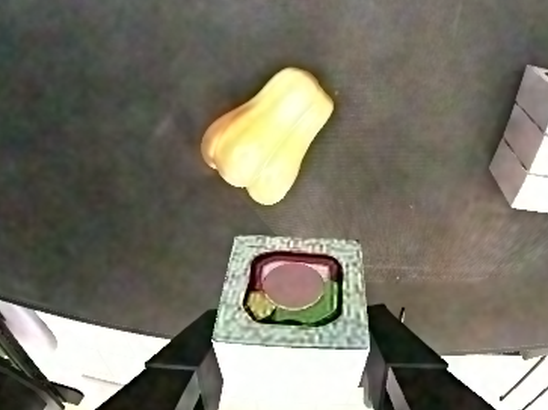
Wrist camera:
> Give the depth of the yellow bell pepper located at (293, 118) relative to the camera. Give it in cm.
16.9 centimeters.
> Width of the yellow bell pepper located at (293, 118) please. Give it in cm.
3.5 centimeters.
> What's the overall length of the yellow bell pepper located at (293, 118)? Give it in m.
0.057 meters.
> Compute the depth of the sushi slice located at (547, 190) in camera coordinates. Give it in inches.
7.2 inches.
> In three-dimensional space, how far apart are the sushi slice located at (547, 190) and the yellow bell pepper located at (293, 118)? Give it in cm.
13.3 centimeters.
